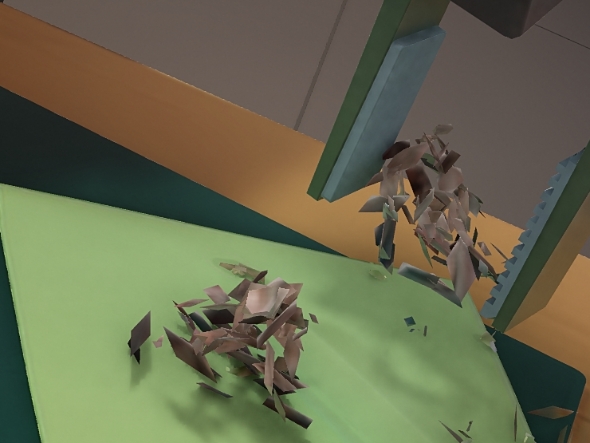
<question>what's the gap in depth from the spot at (37, 357) to the spot at (190, 72)
[meters] Round it.</question>
<answer>1.8 meters</answer>
<question>In this picture, how far from the camera is the spot at (535, 192)? [meters] Round it.</question>
<answer>2.4 meters</answer>
<question>The spot at (57, 91) and the spot at (352, 410): which of them is farther from the lens?</question>
<answer>the spot at (57, 91)</answer>
<question>how far away is the spot at (190, 72) from the spot at (57, 91)
[meters] Round it.</question>
<answer>1.7 meters</answer>
<question>Looking at this photo, what's the depth of the spot at (311, 66)? [meters] Round it.</question>
<answer>2.4 meters</answer>
<question>In this picture, how far from the camera is the spot at (482, 191)? [meters] Round it.</question>
<answer>2.3 meters</answer>
